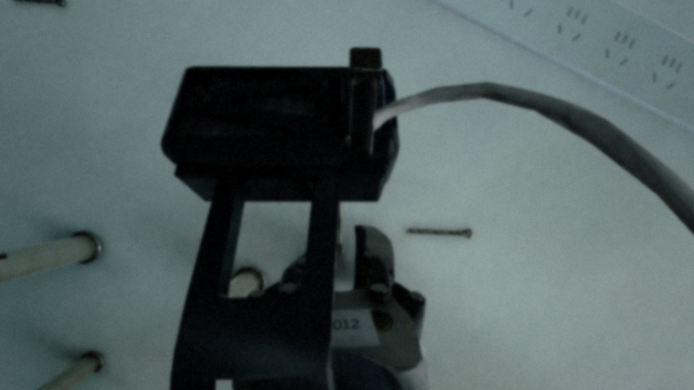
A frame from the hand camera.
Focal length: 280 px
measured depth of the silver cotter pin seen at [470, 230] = 22 centimetres
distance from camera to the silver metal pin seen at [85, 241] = 21 centimetres
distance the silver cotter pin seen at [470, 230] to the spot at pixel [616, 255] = 12 centimetres
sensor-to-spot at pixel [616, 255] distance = 23 centimetres
